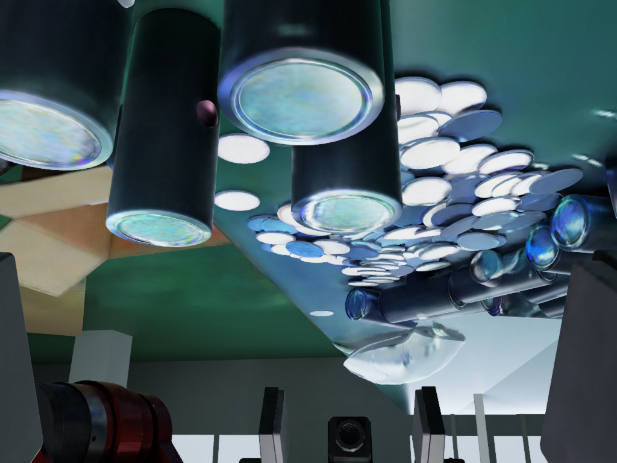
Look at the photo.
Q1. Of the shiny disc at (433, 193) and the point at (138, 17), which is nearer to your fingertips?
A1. point at (138, 17)

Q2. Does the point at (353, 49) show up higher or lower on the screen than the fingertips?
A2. higher

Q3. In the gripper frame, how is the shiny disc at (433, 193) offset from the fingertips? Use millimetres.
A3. right 106 / down 65 / forward 358

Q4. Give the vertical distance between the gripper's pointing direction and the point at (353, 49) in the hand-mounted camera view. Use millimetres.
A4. up 38

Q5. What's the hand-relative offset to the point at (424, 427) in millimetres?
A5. right 56 / down 123 / forward 145

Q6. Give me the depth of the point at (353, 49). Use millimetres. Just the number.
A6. 134

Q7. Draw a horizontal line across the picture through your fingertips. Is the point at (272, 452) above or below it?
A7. below

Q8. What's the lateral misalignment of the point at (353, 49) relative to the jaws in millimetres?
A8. right 14

